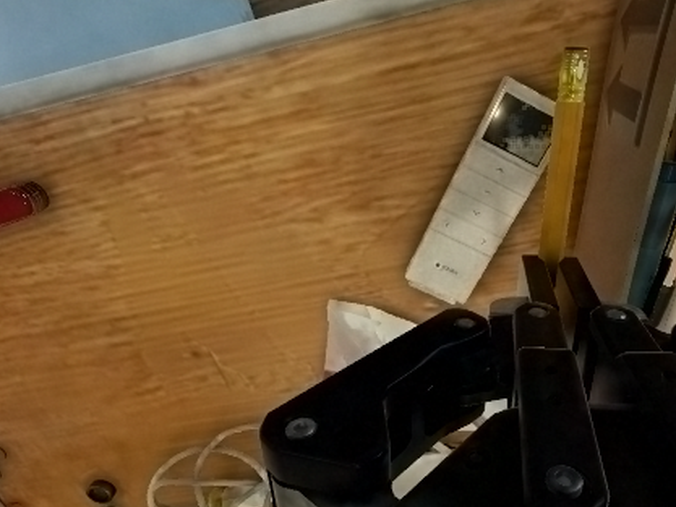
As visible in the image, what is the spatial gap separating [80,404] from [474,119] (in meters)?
0.368

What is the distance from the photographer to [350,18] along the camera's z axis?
0.277 metres

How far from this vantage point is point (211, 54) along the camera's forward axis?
0.303 metres

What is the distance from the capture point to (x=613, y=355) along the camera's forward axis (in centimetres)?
9.6

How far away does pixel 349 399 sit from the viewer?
9.4cm

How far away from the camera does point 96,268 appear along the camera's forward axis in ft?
1.240

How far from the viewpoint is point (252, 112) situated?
30.7 centimetres

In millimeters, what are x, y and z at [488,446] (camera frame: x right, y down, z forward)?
(28, 34, 80)

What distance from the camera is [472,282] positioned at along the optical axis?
0.975 ft

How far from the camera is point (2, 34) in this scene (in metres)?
0.498

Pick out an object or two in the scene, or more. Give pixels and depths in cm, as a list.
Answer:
- white remote control (443, 251): 29.4 cm

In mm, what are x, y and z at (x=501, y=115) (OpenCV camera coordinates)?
(95, -71, 256)

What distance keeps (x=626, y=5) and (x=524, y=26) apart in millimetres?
50
